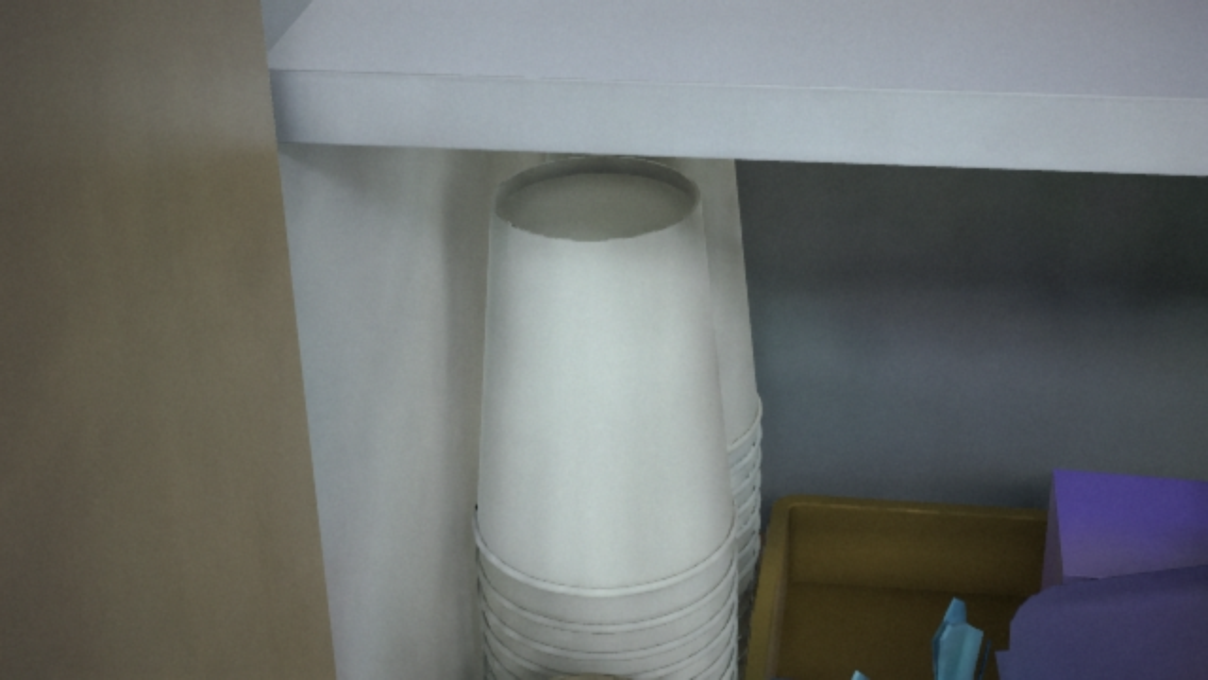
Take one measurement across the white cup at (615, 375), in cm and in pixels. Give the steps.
Physical size ~ 6.6 cm
Opposite edges: (483, 375), (719, 375)
Size in pixels = 719 - 483 = 236 px
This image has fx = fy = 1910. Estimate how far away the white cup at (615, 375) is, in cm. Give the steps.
Depth = focal length * physical size / size in pixels = 1910 * 6.6 / 236 = 53.4 cm
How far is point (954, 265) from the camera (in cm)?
68.2
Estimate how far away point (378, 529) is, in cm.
47.8
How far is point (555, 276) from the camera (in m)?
0.502
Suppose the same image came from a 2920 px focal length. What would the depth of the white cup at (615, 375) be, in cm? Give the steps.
Depth = focal length * physical size / size in pixels = 2920 * 6.6 / 236 = 81.7 cm
